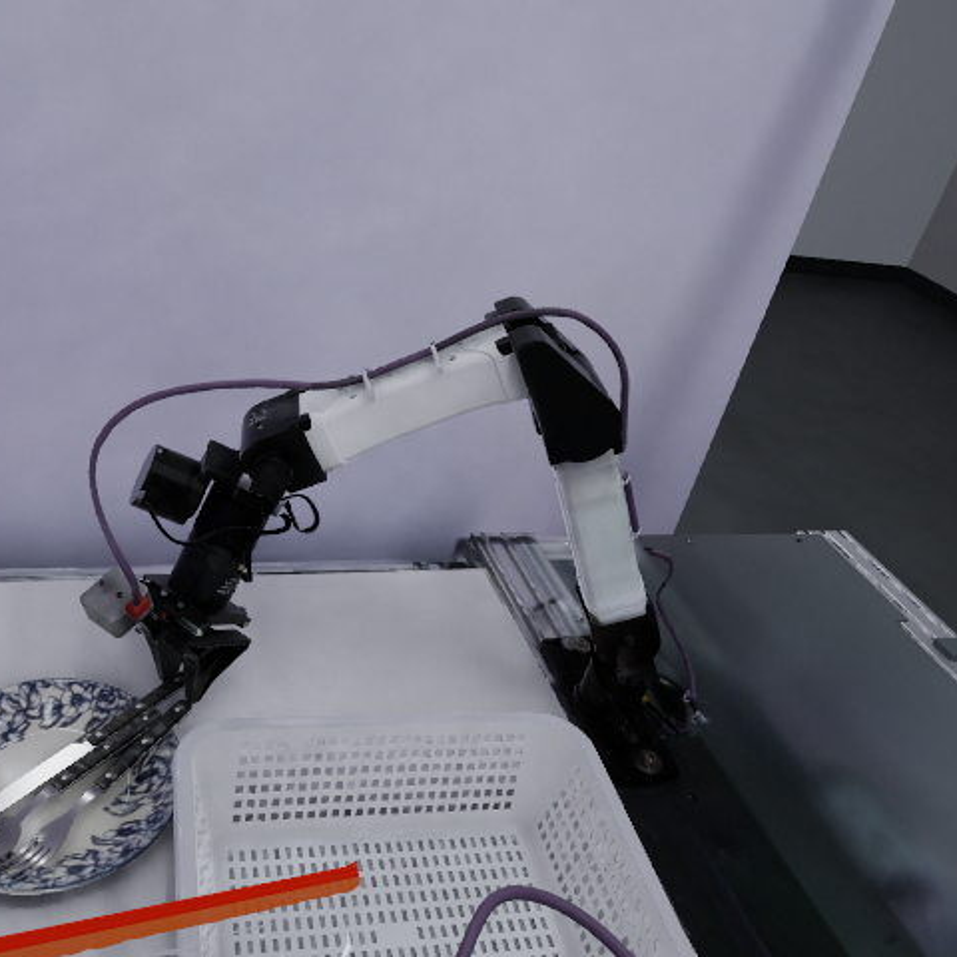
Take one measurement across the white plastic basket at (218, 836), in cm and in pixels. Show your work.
Real size ~ 35.3 cm
Opposite edges: (173, 834), (635, 834)
Apparent size = 635 - 173 = 462 px
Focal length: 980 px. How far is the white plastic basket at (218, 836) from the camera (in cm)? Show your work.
Depth = focal length * real size / apparent size = 980 * 35.3 / 462 = 74.9 cm
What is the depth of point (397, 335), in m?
1.069
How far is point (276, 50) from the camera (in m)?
0.873
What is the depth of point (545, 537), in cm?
128.1
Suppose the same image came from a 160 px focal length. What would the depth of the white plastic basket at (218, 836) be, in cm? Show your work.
Depth = focal length * real size / apparent size = 160 * 35.3 / 462 = 12.2 cm
